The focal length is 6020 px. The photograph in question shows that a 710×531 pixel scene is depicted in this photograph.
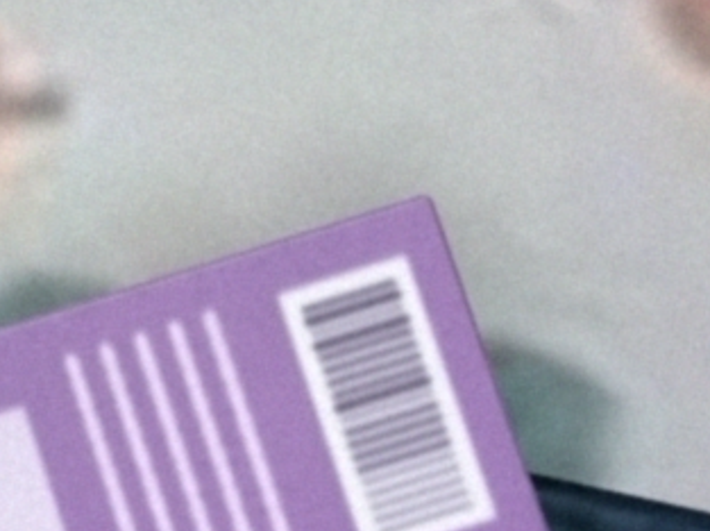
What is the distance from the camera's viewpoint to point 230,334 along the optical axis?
0.638 m

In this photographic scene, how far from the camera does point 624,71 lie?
69.9 centimetres

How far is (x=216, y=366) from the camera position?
2.090ft

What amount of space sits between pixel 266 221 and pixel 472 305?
2.6 centimetres

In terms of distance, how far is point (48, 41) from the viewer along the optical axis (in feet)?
2.291

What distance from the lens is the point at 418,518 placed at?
0.633 meters

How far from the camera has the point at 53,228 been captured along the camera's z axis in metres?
0.692

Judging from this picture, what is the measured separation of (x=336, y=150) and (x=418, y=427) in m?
0.068

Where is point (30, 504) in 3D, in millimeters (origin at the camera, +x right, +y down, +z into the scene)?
(-34, 25, 633)

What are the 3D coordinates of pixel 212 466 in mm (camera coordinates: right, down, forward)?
(-15, 21, 634)

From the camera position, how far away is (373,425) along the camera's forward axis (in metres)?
0.636

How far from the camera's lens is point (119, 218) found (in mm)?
692

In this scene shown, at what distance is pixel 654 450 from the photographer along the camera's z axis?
2.249ft

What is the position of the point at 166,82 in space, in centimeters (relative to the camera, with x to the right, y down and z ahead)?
(-2.2, -2.1, 69.7)
